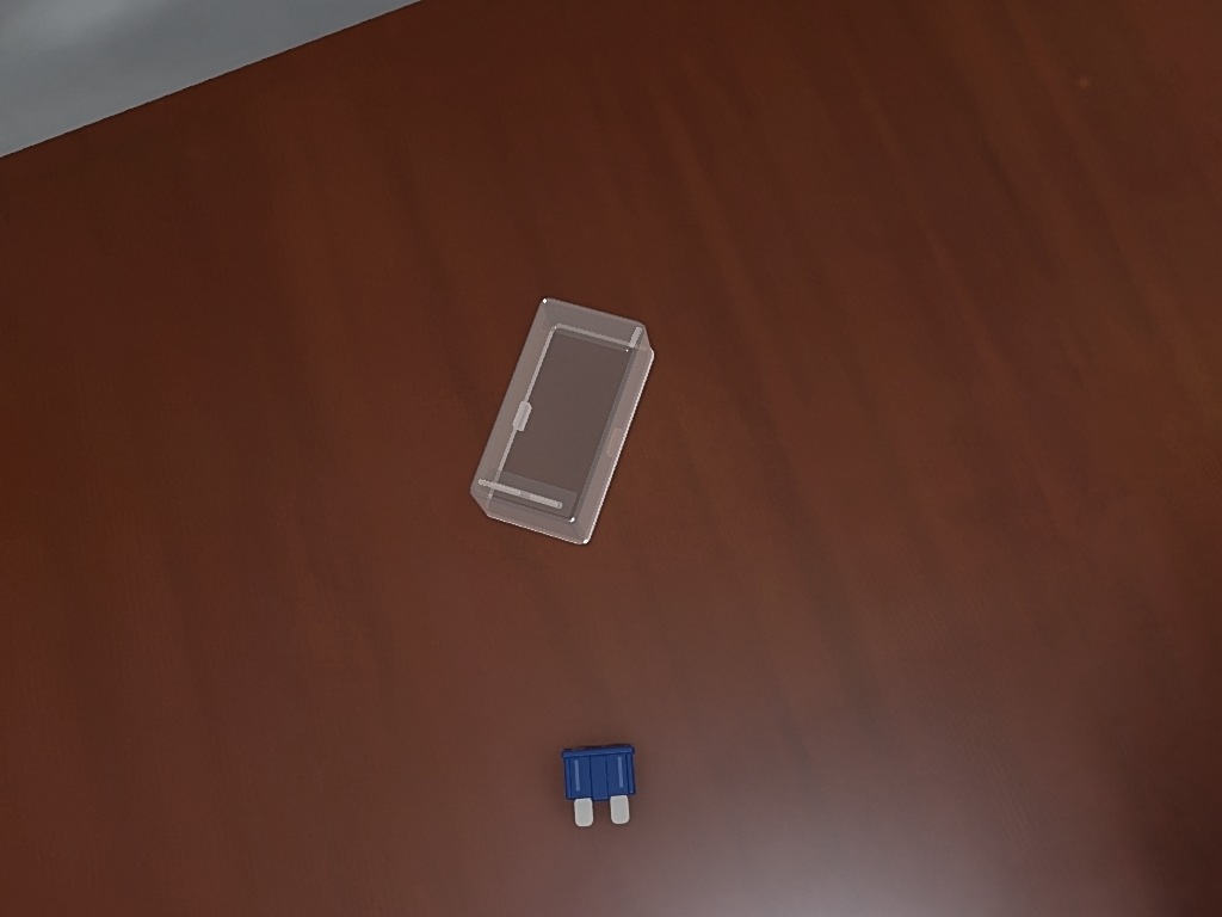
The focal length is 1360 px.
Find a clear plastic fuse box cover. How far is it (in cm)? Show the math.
Location: (573, 459)
Opposite edges: (525, 527), (601, 311)
Span in the image = sqrt((601 - 525)^2 + (527 - 311)^2) = 229 px
Physical span ≈ 6.4 cm
Depth = focal length * physical span / span in the image = 1360 * 6.4 / 229 = 38.0 cm
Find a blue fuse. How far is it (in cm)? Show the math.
Location: (615, 771)
Opposite edges: (565, 789), (634, 783)
Span in the image = sqrt((634 - 565)^2 + (789 - 783)^2) = 69 px
Physical span ≈ 1.8 cm
Depth = focal length * physical span / span in the image = 1360 * 1.8 / 69 = 35.5 cm
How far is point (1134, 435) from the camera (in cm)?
37.4
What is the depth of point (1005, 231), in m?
0.397
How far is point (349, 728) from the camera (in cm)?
37.6
